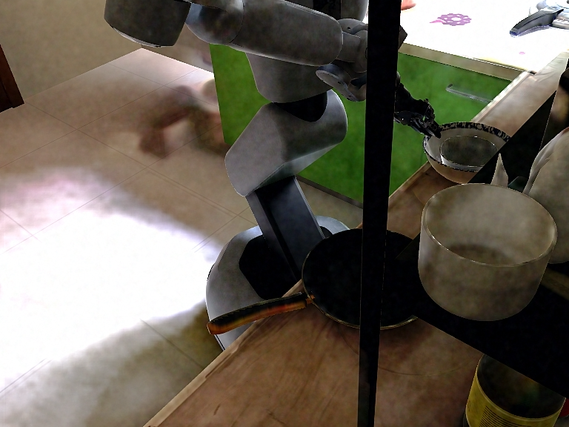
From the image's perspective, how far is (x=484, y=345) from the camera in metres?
0.45

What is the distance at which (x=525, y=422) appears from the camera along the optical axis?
1.950 ft

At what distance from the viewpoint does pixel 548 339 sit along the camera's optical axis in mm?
445

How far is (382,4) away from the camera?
32.6cm

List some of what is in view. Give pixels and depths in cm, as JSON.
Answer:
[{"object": "black frying pan", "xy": [334, 280], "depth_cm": 91.2}, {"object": "beige-grey round container", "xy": [472, 233], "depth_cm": 51.9}]

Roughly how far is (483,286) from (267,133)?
86.9 cm

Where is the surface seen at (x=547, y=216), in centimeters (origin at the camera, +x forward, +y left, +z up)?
(44.8, -21.6, -0.2)

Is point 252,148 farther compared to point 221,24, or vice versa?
point 252,148

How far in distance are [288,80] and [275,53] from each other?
0.37 meters

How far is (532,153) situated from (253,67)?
641 mm

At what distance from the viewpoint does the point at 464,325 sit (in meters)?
0.46

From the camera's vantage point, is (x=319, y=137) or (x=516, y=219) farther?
(x=319, y=137)

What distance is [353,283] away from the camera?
0.91m

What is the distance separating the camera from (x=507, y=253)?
50.9 cm

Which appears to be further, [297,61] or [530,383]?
[297,61]

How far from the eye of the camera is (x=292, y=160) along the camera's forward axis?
4.042 ft

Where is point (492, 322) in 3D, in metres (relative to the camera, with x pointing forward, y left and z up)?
(0.461, -0.175, -0.092)

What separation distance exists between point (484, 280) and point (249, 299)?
3.788ft
